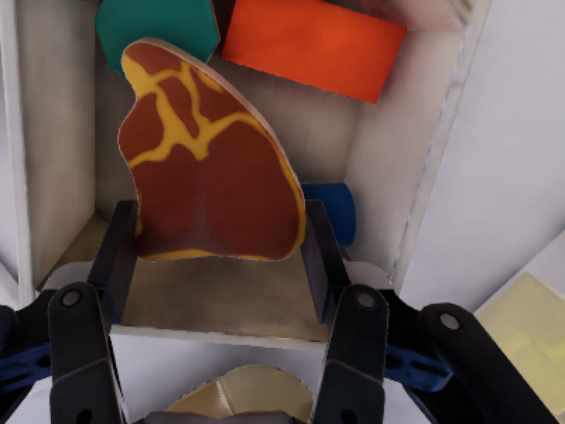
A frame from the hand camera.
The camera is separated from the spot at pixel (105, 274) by 9.7cm.
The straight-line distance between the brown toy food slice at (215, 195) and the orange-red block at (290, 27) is 6.4cm.
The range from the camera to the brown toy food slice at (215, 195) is 11.9cm.
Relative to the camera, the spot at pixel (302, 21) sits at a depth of 11.0cm.
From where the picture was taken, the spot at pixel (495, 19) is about 15.5cm away.
